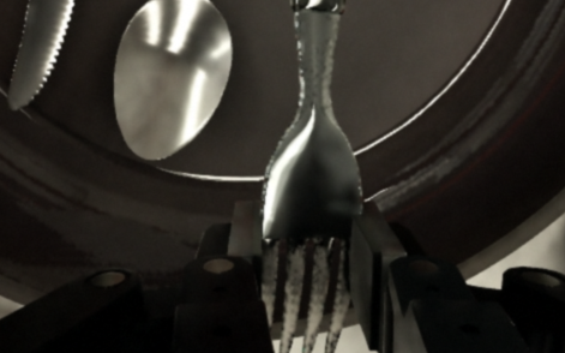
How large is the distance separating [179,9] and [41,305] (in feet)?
0.492

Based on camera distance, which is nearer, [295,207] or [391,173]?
[295,207]

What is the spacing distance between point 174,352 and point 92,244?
0.541ft

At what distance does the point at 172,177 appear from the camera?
24.0 centimetres

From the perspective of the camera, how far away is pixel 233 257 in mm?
106

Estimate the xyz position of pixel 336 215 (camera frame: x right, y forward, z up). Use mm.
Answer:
(12, 132, -9)

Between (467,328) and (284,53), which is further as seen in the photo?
(284,53)

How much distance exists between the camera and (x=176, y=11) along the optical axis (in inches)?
8.35

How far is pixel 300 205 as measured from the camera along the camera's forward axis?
129 millimetres

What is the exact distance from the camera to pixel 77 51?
0.711ft

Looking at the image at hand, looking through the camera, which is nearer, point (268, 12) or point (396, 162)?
point (268, 12)

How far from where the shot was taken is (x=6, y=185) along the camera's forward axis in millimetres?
215

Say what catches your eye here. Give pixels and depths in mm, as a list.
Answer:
- fork (329,183): 130 mm
- spoon (150,75): 214 mm

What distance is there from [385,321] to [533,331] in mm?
25

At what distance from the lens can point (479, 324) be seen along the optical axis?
7.4 centimetres

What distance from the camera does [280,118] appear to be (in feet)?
0.769

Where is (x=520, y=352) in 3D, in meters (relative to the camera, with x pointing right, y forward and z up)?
(0.028, 0.069, -0.021)

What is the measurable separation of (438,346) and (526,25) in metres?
0.191
